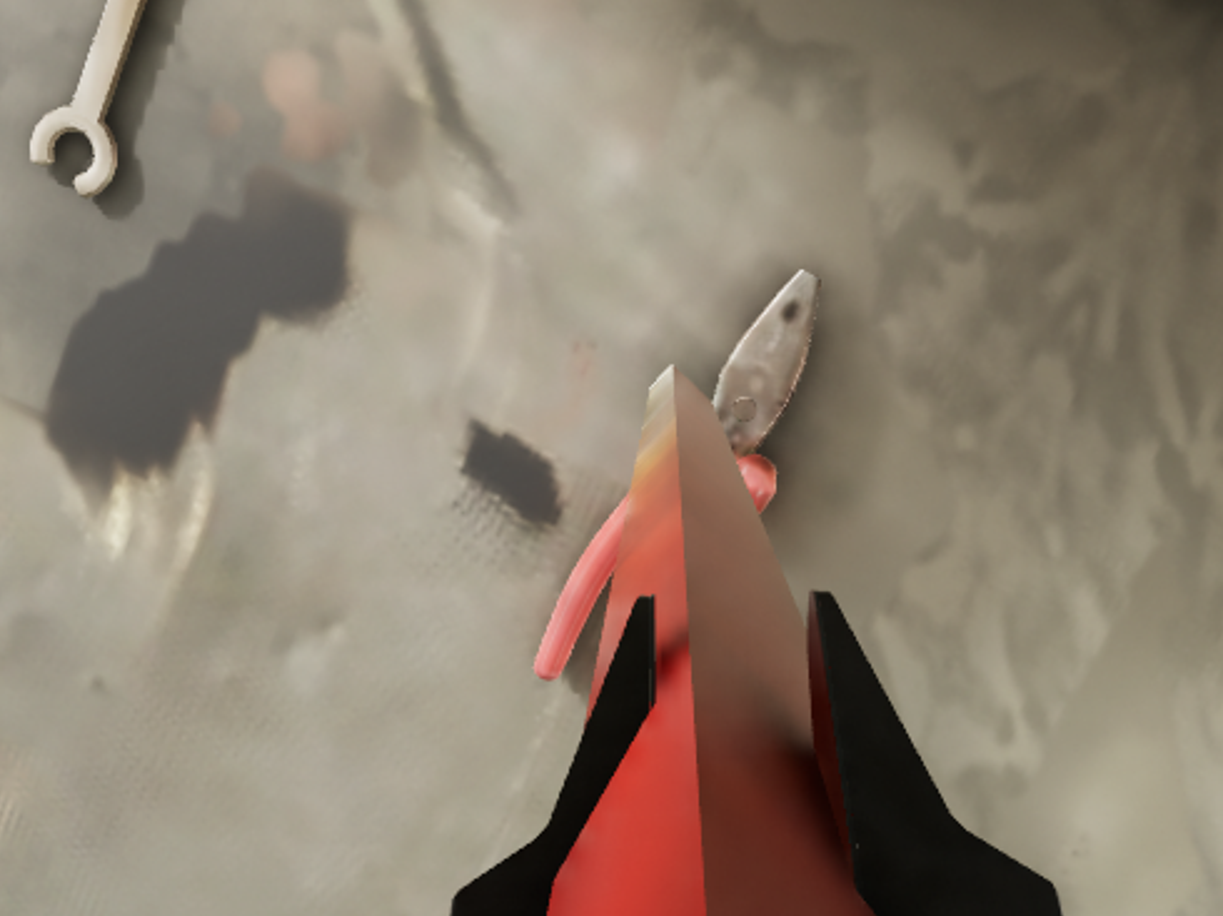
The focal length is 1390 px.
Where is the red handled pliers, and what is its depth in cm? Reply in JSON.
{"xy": [750, 403], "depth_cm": 55.0}
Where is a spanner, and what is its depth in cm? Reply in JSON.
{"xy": [98, 91], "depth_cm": 56.3}
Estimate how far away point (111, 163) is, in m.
0.567
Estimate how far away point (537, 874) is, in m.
0.087
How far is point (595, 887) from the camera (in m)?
0.078
